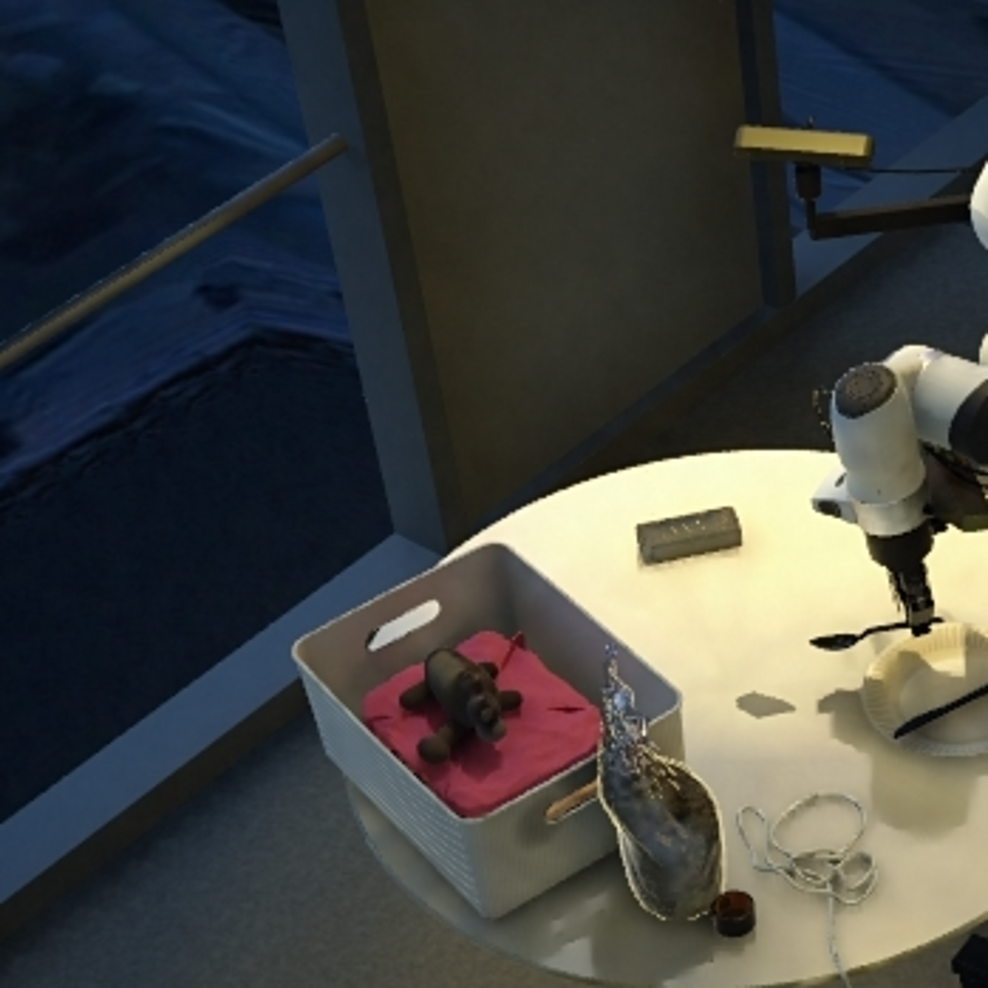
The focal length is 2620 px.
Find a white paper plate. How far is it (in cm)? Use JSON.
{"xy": [895, 692], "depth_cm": 301.0}
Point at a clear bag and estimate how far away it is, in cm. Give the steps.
Location: (672, 808)
Edges: (605, 646), (698, 916)
Span in the image = sqrt((698 - 605)**2 + (916 - 646)**2) = 286 px
Real span ~ 30.2 cm
Depth = focal length * real span / span in the image = 2620 * 30.2 / 286 = 276.7 cm
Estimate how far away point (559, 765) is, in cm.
286.3
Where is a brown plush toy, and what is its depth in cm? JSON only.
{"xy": [474, 680], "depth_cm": 285.7}
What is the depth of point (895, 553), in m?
2.875
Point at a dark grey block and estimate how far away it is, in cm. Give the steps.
Location: (680, 542)
Edges: (637, 546), (741, 525)
Span in the image = sqrt((741 - 637)**2 + (546 - 525)**2) = 106 px
Real span ~ 13.1 cm
Depth = focal length * real span / span in the image = 2620 * 13.1 / 106 = 323.8 cm
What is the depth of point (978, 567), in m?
3.166
